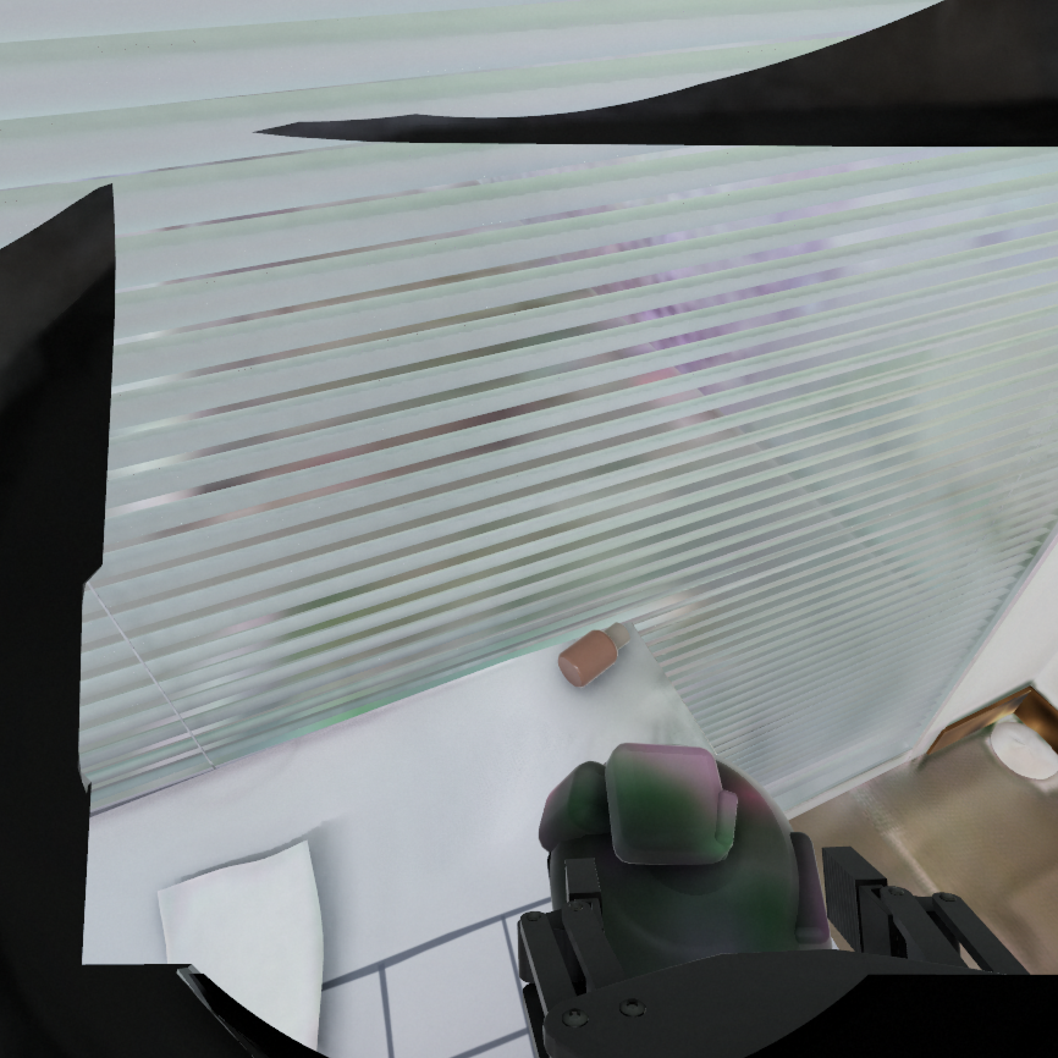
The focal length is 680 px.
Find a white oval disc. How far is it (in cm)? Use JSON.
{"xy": [1004, 738], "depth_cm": 124.8}
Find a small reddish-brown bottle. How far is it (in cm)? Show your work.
Location: (585, 649)
Opposite edges: (564, 675), (611, 640)
Span in the image = √((611 - 564)² + (675 - 640)²) = 59 px
Real span ≈ 4.3 cm
Depth = focal length · real span / span in the image = 680 · 4.3 / 59 = 49.6 cm
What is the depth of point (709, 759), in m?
0.234
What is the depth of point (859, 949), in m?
0.165
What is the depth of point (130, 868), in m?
0.414
